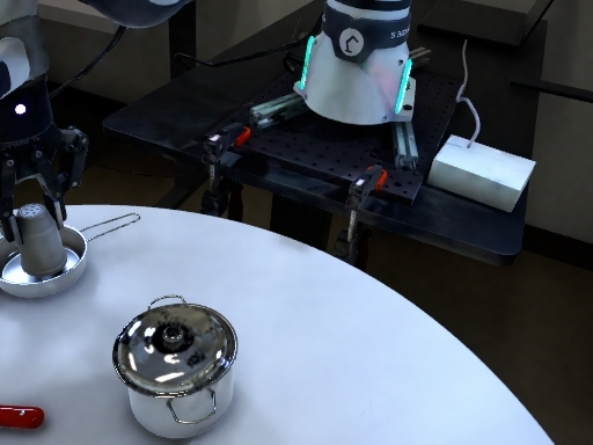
Estimate the distance that separates the red-handled fork @ [7, 416] and the lid @ [181, 363]. Round it. -> The Euclidean distance from the red-handled fork @ [7, 416] to the lid @ [181, 363] measures 16 centimeters.
depth of the red-handled fork @ [7, 416]
Round it. -> From where the picture was taken, the red-handled fork @ [7, 416] is about 43 centimeters away.
What's the z-distance of the silver pot @ [169, 415] from the camera? Round it. -> From the viewpoint of this photo, the silver pot @ [169, 415] is 42 centimeters away.
